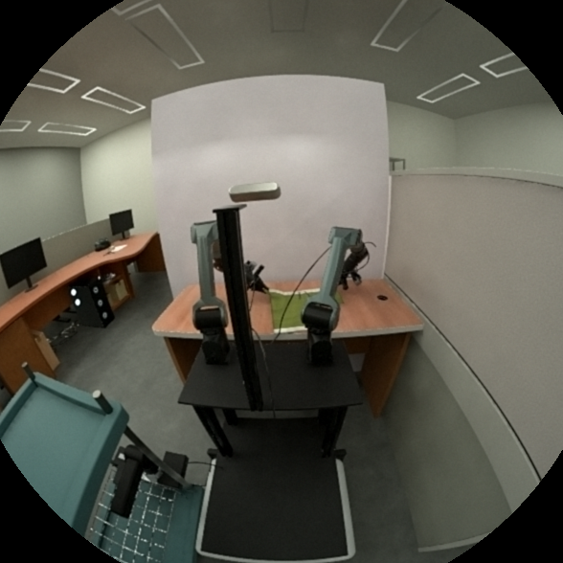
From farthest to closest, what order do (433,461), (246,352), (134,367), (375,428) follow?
(134,367) → (375,428) → (433,461) → (246,352)

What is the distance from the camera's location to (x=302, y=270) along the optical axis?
1156 mm

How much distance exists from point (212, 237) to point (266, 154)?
0.560m

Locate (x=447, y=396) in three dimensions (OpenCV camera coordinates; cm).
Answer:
(56.8, 39.5, 54.5)

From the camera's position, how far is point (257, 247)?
1.111m

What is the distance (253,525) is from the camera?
41.3 centimetres

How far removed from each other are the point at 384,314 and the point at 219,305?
63.6 cm

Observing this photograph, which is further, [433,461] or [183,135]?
[183,135]

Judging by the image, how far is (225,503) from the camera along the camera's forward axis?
48.7 centimetres

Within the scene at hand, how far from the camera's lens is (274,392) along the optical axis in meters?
0.534

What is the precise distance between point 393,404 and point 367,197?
1078mm

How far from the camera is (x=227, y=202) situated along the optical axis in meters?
1.020

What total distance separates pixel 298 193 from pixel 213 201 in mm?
411

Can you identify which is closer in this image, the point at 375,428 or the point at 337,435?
the point at 337,435

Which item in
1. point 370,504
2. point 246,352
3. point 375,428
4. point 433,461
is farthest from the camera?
point 375,428

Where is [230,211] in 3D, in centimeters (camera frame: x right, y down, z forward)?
(-7.2, -9.8, 29.7)

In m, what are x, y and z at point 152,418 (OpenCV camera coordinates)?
(-0.823, 0.871, 1.071)

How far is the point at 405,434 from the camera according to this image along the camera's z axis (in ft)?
2.527

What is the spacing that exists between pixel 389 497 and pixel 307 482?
0.506m

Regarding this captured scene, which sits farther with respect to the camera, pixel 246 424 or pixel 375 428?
pixel 375 428

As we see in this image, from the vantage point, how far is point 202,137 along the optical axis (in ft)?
2.902

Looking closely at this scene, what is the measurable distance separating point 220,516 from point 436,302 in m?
1.084

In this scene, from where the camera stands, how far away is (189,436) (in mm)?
999
